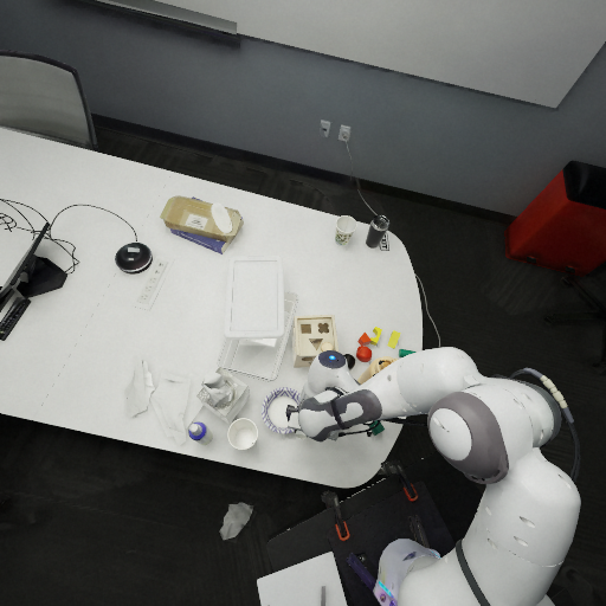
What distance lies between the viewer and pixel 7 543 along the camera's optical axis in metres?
1.521

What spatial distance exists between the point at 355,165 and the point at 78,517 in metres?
2.512

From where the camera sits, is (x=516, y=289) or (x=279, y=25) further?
(x=516, y=289)

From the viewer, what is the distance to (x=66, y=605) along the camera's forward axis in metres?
1.448

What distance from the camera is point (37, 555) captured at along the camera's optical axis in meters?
1.512

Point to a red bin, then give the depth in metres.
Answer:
[566, 206], 2.025 metres

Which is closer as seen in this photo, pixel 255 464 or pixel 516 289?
pixel 255 464

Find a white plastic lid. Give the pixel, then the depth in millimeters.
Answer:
(265, 294), 1260 millimeters

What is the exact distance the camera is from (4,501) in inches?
60.68

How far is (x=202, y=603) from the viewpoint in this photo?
4.889ft

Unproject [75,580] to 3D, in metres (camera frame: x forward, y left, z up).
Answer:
(1.486, 0.950, -1.158)

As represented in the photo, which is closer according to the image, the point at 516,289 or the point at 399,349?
the point at 399,349

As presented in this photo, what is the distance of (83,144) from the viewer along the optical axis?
1.750 metres

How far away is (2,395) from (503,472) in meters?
1.402

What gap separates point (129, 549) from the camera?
1.549 m

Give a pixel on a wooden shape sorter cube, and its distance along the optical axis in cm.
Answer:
[303, 328], 128.6 cm

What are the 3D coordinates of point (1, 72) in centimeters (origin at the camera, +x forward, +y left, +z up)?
(156.5, 132.4, 101.2)

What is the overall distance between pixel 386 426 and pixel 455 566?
0.667 m

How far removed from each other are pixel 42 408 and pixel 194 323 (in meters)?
0.536

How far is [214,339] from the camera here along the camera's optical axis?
1295 mm

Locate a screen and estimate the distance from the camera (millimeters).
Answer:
[45,279], 1308 millimeters
